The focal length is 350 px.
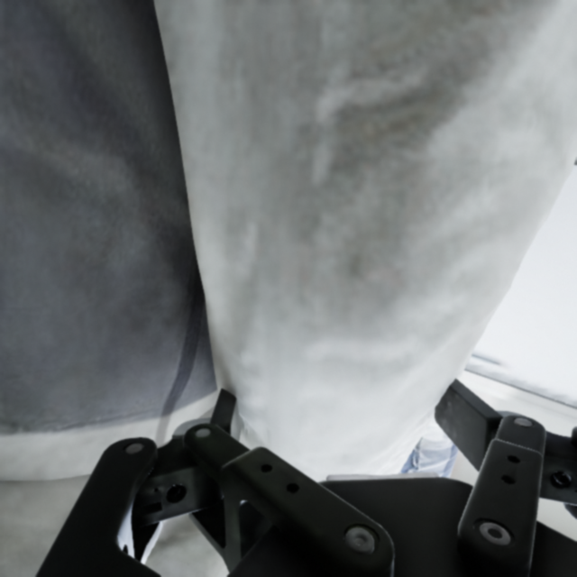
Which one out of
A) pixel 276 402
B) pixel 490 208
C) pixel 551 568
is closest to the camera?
pixel 551 568

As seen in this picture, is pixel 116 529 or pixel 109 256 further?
pixel 109 256

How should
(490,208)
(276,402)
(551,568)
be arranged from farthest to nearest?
(276,402), (490,208), (551,568)

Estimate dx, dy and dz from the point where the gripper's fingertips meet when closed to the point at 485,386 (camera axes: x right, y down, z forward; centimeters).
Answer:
(83.5, 37.9, 137.1)

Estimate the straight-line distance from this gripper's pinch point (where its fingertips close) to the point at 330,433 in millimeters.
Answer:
41

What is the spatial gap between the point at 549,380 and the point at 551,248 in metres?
0.569

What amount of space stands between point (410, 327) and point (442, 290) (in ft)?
0.045

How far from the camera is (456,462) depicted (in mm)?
1594

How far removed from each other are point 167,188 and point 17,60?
0.137 feet

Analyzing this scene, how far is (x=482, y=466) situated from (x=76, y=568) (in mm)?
89

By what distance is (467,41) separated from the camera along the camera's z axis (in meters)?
0.061

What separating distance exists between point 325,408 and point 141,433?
0.231 ft

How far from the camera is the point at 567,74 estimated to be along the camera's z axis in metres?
0.077

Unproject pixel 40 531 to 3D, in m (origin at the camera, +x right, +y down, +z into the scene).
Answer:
(-0.071, 0.070, 0.102)

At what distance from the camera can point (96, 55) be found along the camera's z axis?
85 mm

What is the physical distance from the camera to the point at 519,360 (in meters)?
1.555

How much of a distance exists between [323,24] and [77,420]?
12.0 centimetres

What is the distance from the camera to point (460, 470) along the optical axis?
1593mm

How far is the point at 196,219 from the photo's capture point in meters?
0.090

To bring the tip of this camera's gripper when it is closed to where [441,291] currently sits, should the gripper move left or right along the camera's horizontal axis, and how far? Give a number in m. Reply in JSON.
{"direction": "right", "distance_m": 0.019}

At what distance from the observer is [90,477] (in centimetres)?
8.8

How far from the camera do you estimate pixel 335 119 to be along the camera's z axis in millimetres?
71

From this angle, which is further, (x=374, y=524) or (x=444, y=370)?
(x=444, y=370)

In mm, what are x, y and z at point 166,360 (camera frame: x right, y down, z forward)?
(-44, 26, 128)

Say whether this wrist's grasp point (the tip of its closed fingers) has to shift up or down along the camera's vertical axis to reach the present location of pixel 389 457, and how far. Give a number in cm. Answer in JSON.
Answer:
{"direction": "down", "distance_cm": 2.7}

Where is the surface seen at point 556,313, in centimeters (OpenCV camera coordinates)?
(114.9, 10.6, 151.6)

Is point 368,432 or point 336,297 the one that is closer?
point 336,297
